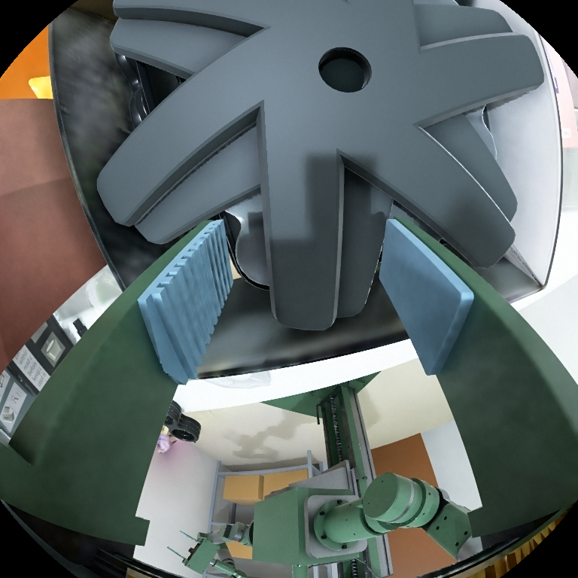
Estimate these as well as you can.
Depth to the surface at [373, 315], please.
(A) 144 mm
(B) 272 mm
(A) 144 mm

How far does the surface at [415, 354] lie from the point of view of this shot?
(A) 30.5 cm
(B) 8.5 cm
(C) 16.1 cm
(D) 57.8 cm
(A) 30.5 cm

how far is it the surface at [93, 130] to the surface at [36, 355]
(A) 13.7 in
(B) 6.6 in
(A) 13.7 in

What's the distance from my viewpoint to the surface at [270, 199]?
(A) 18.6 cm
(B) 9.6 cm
(B) 9.6 cm

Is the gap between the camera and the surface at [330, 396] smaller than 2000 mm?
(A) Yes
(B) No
(A) Yes

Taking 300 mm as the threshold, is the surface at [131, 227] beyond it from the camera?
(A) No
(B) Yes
(A) No

